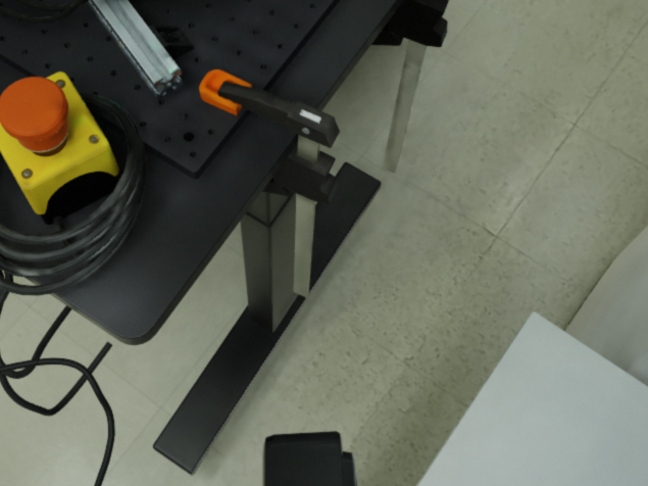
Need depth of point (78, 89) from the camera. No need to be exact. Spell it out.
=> seventy-four centimetres
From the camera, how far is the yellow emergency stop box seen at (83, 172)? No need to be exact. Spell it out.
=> sixty-seven centimetres
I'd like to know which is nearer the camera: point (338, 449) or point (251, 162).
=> point (338, 449)
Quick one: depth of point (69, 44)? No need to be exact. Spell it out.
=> seventy-six centimetres
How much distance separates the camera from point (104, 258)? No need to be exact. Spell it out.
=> sixty-nine centimetres
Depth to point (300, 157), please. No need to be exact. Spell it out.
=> seventy-eight centimetres
